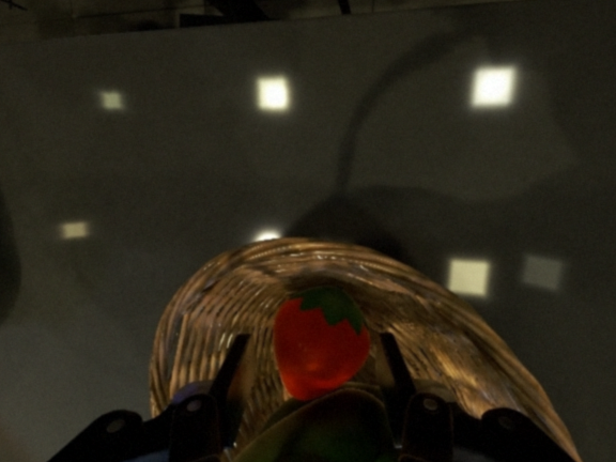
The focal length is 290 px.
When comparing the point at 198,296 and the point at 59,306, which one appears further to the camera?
the point at 59,306

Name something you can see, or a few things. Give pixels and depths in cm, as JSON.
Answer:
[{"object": "red toy", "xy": [330, 356], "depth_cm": 11.5}]

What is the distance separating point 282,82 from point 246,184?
5.5 cm

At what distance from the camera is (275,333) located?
0.13 meters

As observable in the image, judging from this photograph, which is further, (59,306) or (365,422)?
(59,306)

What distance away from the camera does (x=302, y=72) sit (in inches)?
5.66

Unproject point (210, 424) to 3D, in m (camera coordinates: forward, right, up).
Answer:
(0.080, -0.026, -0.052)

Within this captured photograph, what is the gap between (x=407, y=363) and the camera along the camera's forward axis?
15.1 cm

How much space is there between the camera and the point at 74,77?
0.18 metres

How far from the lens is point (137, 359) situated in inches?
8.25

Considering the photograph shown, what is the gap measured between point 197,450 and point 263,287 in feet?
0.22

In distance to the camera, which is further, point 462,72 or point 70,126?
point 70,126

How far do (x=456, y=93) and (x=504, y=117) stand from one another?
2.3 centimetres

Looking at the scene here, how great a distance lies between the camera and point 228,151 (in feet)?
0.53

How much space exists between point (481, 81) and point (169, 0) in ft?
4.54

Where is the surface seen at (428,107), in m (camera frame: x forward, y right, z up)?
(0.131, 0.055, 0.056)

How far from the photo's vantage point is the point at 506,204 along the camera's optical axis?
13.0cm

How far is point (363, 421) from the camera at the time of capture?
109 mm
